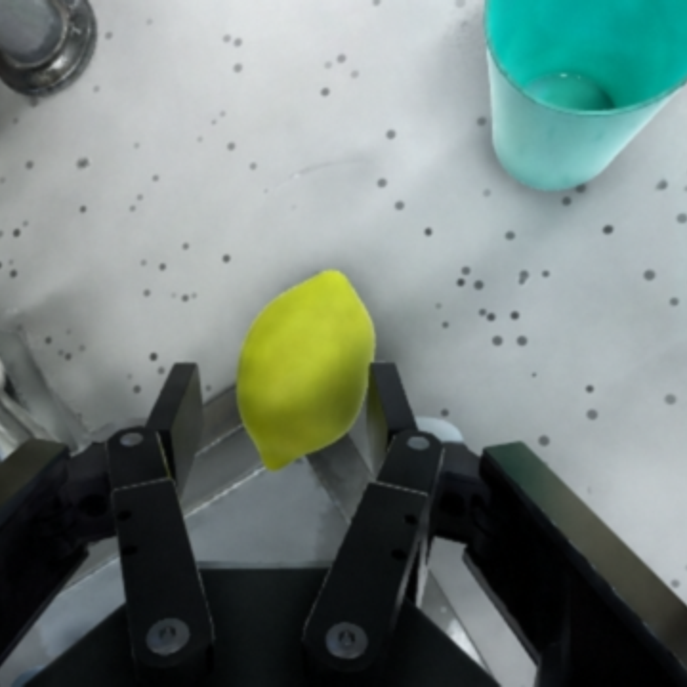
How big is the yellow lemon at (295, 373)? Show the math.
Physical span ≈ 4.4 cm
Endpoints: (236, 403), (373, 334)
Apparent span = √((373 − 236)² + (403 − 334)²) = 153 px
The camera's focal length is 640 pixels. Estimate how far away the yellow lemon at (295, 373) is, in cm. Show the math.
Distance from the camera = focal length × physical span ÷ apparent span = 640 × 4.4 ÷ 153 = 18.4 cm
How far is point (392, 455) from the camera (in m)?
0.133
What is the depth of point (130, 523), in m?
0.107
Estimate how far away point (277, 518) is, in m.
0.276
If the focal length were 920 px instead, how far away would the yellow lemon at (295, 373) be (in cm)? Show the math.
Distance from the camera = focal length × physical span ÷ apparent span = 920 × 4.4 ÷ 153 = 26.5 cm
